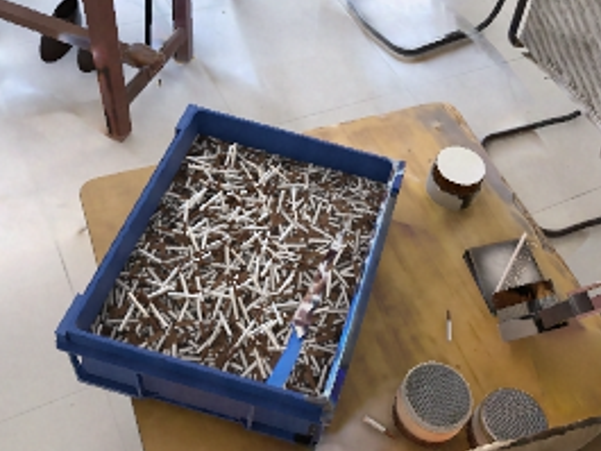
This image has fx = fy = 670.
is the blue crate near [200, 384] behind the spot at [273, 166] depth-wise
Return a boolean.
false

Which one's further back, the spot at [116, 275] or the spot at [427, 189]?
the spot at [427, 189]

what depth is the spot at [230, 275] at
about 801 mm

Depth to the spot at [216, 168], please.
about 893 mm

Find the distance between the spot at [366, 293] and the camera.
about 790 mm

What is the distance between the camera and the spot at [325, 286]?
about 802 mm

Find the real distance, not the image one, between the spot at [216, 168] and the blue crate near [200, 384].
about 300 mm

